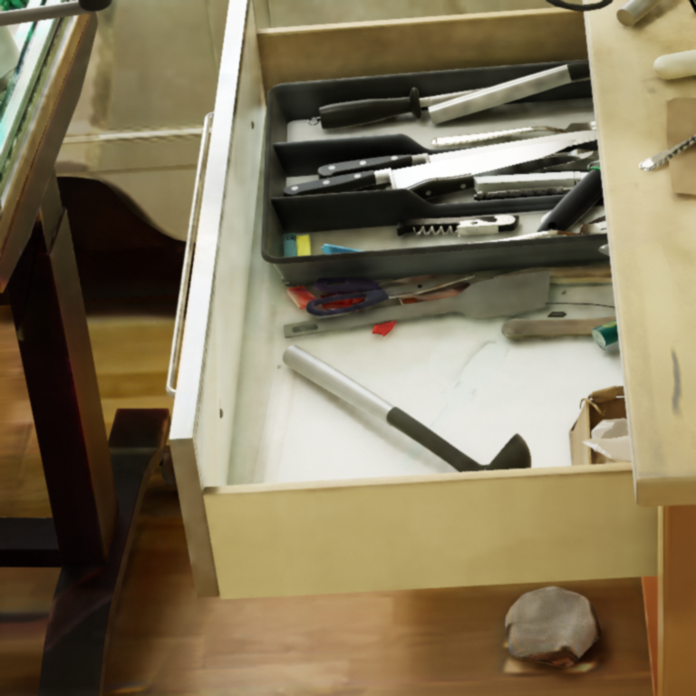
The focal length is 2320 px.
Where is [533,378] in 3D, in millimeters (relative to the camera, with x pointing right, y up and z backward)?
(174, -28, -2173)

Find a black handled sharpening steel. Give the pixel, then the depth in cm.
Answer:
(349, 110), 252.6 cm

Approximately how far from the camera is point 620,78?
2220mm

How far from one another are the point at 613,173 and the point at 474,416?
25.7cm

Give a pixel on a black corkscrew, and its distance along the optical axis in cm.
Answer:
(417, 226), 236.3 cm

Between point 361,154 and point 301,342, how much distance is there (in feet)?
0.979

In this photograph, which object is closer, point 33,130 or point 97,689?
point 33,130

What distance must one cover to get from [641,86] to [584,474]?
46.4cm

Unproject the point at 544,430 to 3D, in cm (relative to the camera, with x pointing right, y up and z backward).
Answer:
(17.9, -7.5, -211.1)

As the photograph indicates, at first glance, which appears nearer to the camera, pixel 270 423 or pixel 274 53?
pixel 270 423

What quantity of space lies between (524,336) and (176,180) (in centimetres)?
119.4

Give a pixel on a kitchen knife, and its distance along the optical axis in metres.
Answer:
[464,183], 2.408 metres

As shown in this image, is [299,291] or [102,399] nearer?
[299,291]

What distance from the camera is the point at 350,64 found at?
257.2 cm

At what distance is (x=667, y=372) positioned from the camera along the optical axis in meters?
1.853

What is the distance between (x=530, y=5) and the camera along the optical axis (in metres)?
3.118

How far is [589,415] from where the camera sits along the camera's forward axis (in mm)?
2088

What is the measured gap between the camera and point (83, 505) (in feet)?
9.168

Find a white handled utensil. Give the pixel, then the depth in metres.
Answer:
(675, 64), 2.202 metres

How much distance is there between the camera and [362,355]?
2225 mm

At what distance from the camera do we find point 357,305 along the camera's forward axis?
226.2 centimetres

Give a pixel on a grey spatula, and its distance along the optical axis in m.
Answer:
(519, 298), 2.263 m
